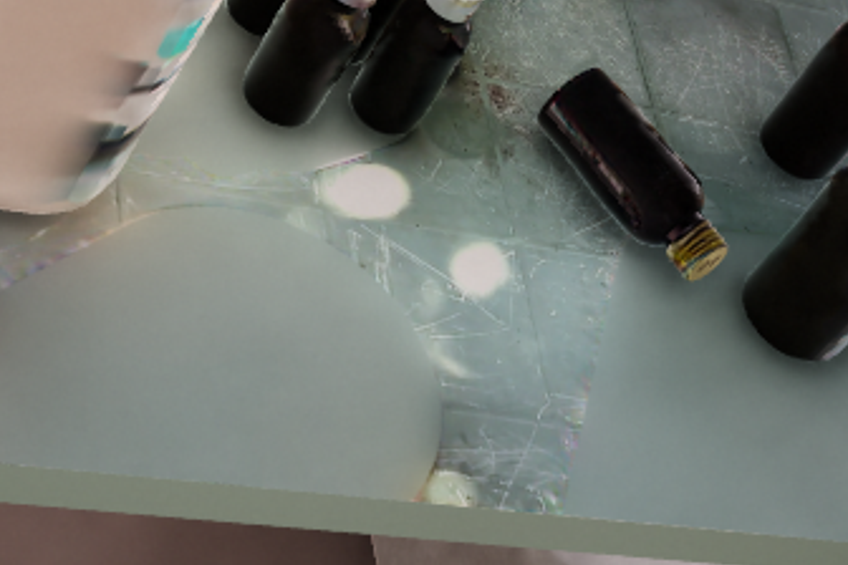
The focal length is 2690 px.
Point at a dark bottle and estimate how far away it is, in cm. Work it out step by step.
Position in the image: (584, 129)
Endpoints: (560, 87), (683, 230)
Apparent size = √((683 − 560)² + (230 − 87)²) = 189 px
Real size ≈ 9.9 cm
Depth = focal length × real size ÷ apparent size = 2690 × 9.9 ÷ 189 = 140.9 cm
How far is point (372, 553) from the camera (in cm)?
216.2
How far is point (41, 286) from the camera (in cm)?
122.5
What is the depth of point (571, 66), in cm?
149.2
